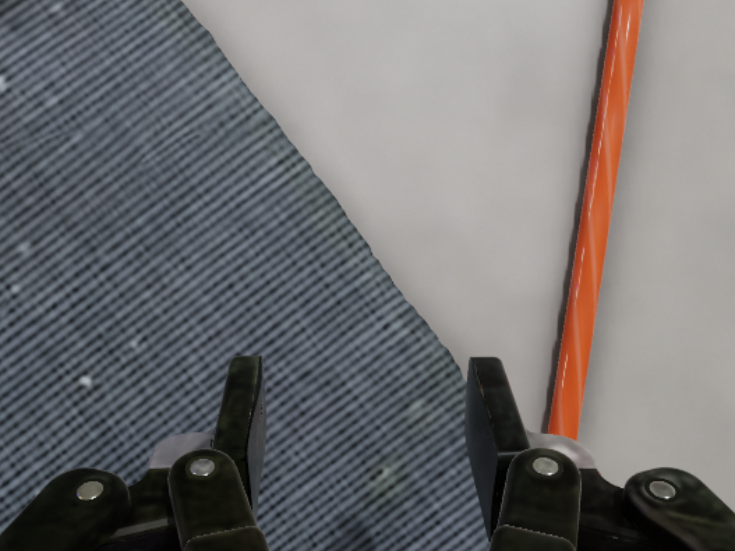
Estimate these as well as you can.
Is the orange-red tube near [631, 10] less than 200 mm away from where the picture was taken? Reply YES or NO. NO
Give me the range from the camera to the point at [370, 370]. Around 254 mm
Please give distance of the orange-red tube near [631, 10] from the point at [191, 18]. Around 128 mm
What's the depth to the point at [631, 392]? Around 263 mm
Between the point at [370, 370] and the point at [631, 392], what's the distance? Around 80 mm
The point at [603, 427]: less than 100 mm from camera? Reply YES or NO. NO
quick q: the point at [282, 59] under 100 mm from the cam? Reply YES or NO. NO
